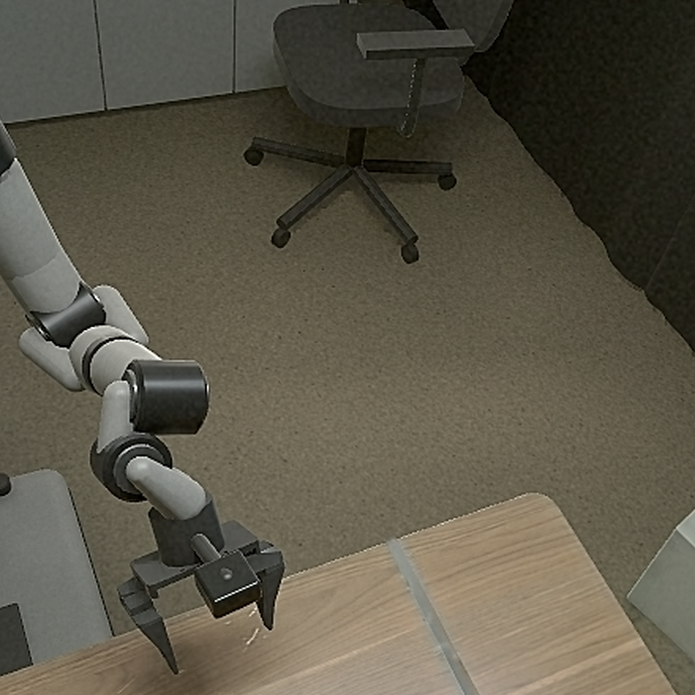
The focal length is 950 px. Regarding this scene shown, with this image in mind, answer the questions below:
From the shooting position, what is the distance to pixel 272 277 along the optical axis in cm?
261.0

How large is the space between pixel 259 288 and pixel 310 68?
579mm

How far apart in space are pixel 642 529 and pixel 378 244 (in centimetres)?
109.9

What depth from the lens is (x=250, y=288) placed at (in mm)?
2573

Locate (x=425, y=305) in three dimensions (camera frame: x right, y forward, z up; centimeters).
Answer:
(21.5, 260.1, 11.4)

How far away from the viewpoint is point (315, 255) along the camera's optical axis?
268.6 centimetres

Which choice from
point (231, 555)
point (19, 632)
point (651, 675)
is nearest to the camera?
point (231, 555)

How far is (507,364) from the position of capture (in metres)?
2.491

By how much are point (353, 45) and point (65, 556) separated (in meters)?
1.496

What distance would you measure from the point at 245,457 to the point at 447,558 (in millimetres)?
1168

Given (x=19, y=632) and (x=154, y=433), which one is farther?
(x=19, y=632)

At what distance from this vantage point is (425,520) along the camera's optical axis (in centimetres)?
214.5

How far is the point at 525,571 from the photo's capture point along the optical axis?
109.5 cm

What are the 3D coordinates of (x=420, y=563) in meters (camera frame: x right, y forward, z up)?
(0.085, 1.089, -0.251)

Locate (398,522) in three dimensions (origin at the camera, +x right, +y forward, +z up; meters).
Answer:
(0.117, 2.135, -0.396)

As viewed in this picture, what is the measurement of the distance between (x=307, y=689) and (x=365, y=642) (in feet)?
0.270

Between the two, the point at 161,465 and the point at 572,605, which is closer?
the point at 161,465

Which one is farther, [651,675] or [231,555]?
[651,675]

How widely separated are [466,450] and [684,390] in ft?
2.176

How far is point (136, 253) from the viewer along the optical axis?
2.613 meters

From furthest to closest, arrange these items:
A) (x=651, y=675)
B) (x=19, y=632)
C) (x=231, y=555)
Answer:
(x=19, y=632) → (x=651, y=675) → (x=231, y=555)

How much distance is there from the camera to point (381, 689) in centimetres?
98.5

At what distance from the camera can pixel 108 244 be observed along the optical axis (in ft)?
8.612
